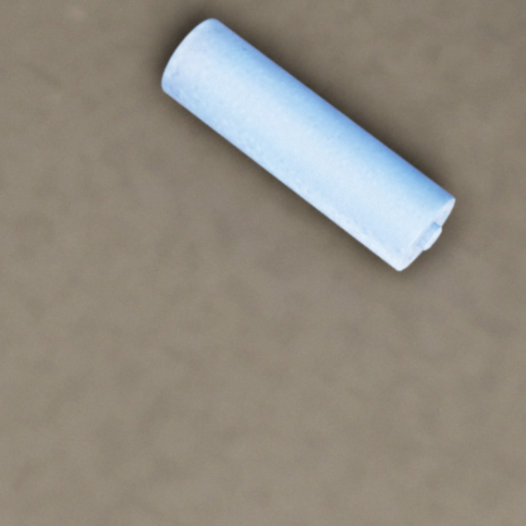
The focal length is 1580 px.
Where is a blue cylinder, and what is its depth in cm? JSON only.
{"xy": [308, 158], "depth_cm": 24.7}
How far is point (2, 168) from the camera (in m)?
0.26
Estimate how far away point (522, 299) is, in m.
0.26
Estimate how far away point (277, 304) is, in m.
0.26
